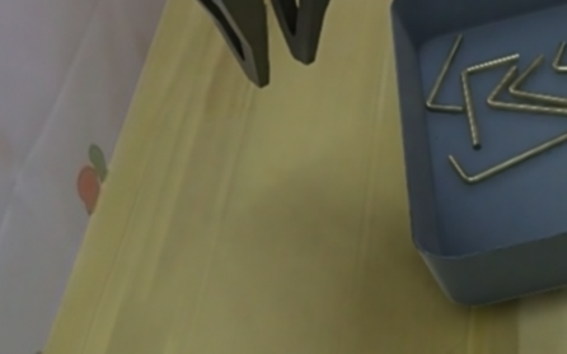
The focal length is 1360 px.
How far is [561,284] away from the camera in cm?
67.7

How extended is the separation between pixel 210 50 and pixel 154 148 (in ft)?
0.343

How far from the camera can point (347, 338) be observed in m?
0.705

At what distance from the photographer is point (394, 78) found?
86.6cm

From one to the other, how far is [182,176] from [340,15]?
0.173 metres

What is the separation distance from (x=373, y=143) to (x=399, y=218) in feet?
0.245

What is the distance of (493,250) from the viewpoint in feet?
2.149

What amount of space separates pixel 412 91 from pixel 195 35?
22.8cm

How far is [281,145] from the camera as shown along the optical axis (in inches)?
33.43

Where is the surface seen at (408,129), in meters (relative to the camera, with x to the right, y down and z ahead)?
(0.070, -0.027, 0.760)

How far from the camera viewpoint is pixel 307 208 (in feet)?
2.608

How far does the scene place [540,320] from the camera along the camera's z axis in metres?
0.671

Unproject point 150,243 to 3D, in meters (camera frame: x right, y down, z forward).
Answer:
(-0.078, 0.039, 0.816)

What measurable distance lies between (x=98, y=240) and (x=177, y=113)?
118mm

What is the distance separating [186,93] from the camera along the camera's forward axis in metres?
0.928

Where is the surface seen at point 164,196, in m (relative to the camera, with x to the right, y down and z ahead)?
(-0.073, 0.012, 0.847)

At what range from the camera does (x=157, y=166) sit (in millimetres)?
874
